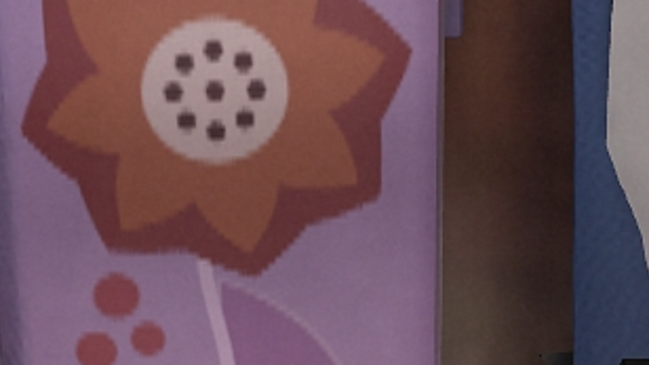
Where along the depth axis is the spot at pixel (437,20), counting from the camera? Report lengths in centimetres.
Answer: 22.1
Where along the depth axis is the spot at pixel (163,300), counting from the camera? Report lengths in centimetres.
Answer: 22.9
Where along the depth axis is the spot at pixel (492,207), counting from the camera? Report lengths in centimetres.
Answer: 26.7
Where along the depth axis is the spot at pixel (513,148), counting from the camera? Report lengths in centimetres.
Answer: 26.4
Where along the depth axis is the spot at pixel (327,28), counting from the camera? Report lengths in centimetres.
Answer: 21.9
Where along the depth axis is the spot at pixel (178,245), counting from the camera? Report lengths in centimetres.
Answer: 22.6
